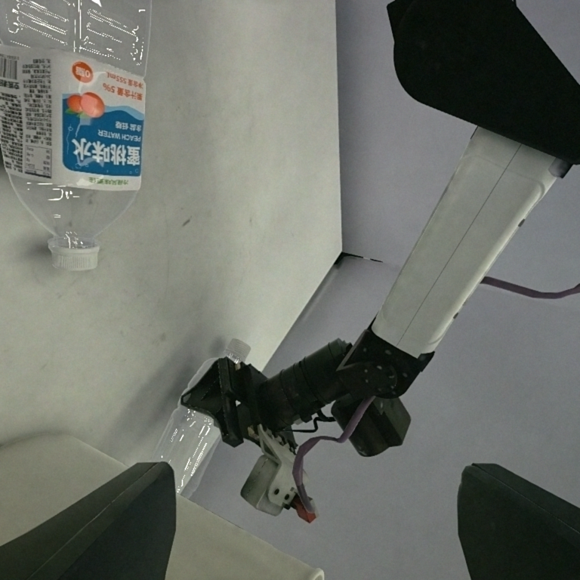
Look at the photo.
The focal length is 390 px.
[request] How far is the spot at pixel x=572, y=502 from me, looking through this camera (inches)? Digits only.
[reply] 20.4
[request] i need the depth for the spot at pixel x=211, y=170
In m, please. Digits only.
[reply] 0.422
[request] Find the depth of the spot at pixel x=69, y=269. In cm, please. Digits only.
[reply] 26.2
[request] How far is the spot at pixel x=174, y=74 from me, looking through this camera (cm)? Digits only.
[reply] 34.3
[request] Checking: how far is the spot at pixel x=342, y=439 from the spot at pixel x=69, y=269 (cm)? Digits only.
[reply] 29.6
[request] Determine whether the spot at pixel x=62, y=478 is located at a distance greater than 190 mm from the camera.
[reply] Yes
